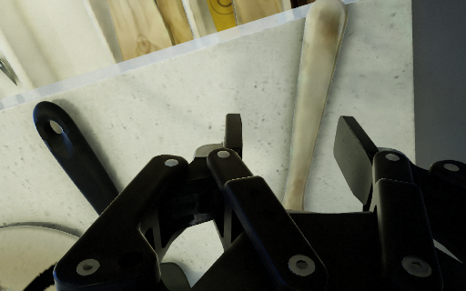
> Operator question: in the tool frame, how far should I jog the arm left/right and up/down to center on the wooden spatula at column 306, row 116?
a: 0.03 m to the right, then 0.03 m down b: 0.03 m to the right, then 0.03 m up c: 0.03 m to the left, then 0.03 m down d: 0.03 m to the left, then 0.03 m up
a
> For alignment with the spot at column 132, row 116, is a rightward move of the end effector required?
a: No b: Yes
a
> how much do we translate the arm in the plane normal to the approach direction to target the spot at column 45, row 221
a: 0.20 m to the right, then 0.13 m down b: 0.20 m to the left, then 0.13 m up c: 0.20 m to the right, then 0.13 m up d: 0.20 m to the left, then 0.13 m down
d
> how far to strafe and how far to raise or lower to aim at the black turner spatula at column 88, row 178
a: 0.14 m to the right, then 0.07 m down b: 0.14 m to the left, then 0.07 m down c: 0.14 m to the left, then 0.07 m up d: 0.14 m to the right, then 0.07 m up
b
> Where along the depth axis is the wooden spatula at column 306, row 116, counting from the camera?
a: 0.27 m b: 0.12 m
a
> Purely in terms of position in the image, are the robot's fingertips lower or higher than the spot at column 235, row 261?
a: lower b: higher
b
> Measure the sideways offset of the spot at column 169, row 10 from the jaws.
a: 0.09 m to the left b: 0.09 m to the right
a
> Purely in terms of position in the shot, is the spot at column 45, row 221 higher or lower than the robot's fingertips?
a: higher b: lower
b
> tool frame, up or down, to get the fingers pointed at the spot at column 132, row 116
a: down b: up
a
